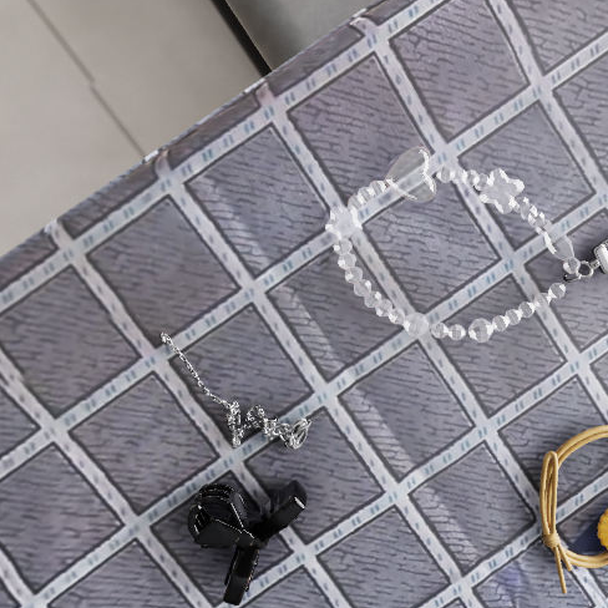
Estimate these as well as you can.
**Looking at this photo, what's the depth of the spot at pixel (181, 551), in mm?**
220 mm.

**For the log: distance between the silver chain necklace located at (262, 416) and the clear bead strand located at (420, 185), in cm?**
9.4 cm.

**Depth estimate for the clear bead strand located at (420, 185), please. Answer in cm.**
20.0 cm.

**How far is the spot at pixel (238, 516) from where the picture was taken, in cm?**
19.9 cm.

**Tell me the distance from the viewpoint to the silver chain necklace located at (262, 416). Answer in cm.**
21.0 cm.

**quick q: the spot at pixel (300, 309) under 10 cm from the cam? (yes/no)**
No.

